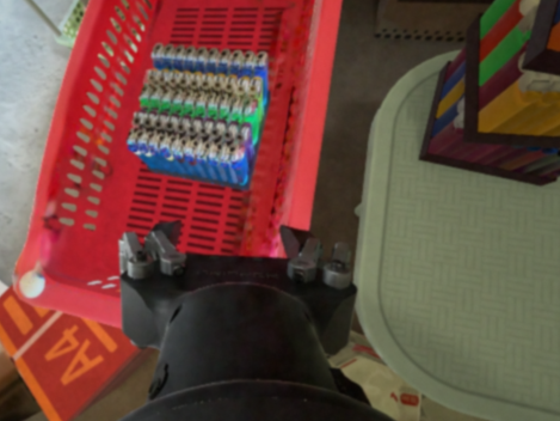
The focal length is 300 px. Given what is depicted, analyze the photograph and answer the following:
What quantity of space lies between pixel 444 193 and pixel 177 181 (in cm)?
32.3

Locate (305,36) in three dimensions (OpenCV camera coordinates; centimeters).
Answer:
(2.3, -22.1, 40.5)

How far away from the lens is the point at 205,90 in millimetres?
300

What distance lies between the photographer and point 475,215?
409 mm

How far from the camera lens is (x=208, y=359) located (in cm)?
6.1

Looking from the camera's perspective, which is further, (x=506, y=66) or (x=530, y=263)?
(x=530, y=263)

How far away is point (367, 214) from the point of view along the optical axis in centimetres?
40.6

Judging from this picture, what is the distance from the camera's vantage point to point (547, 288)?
0.39 metres

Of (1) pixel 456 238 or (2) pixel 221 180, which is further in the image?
(1) pixel 456 238

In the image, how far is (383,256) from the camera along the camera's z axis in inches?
15.58

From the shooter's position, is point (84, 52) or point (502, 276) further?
point (502, 276)

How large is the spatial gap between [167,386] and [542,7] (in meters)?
0.34

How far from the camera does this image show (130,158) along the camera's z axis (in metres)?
0.37

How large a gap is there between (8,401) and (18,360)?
18.9 centimetres

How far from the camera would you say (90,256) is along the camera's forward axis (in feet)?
1.08

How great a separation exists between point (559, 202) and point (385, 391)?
14.32 inches

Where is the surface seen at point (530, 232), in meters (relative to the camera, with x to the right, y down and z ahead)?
(0.264, 0.025, 0.406)

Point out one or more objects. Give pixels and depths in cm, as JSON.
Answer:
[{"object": "carton", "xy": [7, 412], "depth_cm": 60.4}]
